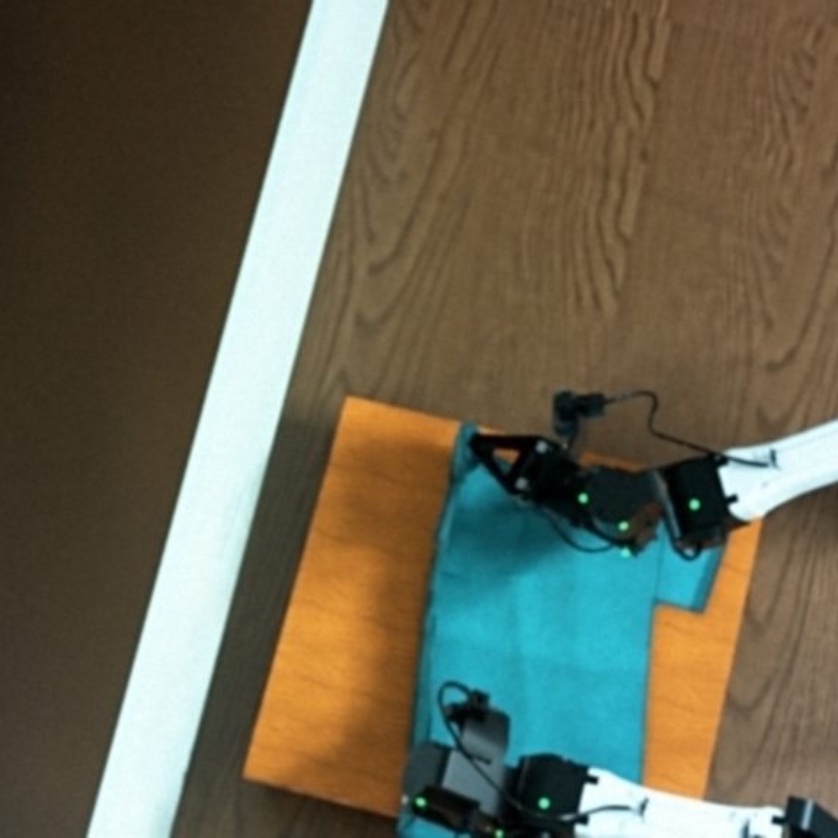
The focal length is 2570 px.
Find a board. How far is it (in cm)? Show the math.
Position in the image: (326, 671)
Opposite edges: (320, 797), (416, 413)
Size in the image = sqrt((416 - 320)^2 + (797 - 413)^2) = 396 px
Actual size: about 43.5 cm
Distance from the camera = focal length * actual size / size in the image = 2570 * 43.5 / 396 = 282.3 cm
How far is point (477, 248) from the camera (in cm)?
298.2
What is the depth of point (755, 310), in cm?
294.8
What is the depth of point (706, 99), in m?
3.042
